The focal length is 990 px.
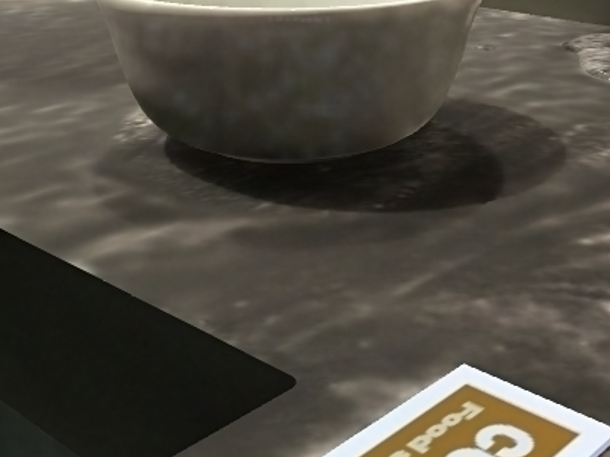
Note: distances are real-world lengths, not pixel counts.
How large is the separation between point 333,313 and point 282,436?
0.146 feet

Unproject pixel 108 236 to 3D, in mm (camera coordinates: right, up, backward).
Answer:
(-49, -2, -246)

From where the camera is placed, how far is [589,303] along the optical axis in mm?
211

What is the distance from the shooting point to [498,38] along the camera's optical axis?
45.1 centimetres

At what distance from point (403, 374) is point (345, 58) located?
9.9cm

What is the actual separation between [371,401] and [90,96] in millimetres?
224

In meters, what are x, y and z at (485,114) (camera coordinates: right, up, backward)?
(0.062, 0.040, -0.340)

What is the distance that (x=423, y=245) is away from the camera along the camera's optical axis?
239 millimetres

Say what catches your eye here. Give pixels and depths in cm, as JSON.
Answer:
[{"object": "white bowl", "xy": [330, 76], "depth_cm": 25.6}]

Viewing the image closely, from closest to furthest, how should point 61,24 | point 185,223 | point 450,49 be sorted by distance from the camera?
point 185,223 → point 450,49 → point 61,24

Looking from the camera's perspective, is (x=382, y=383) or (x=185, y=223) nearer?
(x=382, y=383)

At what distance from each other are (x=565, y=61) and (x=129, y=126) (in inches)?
7.44

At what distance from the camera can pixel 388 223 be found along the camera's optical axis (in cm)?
25.2

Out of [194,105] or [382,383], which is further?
[194,105]

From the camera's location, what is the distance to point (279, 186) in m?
0.277

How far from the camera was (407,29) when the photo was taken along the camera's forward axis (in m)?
0.256

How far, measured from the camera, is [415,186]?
0.906 feet

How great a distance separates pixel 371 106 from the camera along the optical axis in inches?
10.46
